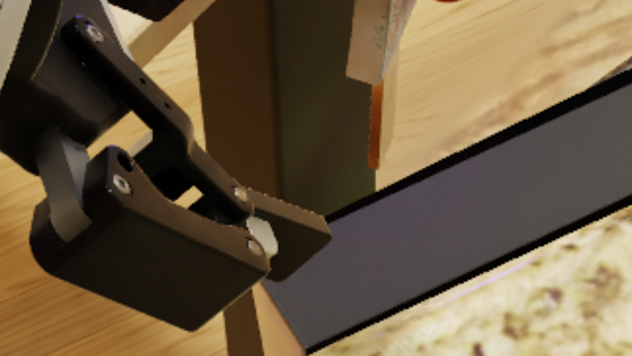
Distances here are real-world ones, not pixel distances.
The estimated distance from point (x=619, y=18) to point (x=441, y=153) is 190 mm.
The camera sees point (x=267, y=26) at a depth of 1038 mm.
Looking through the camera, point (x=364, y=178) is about 1226 mm away.
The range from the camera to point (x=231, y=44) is 1072 mm.
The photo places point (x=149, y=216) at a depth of 586 mm.
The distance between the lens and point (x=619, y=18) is 1946 mm.
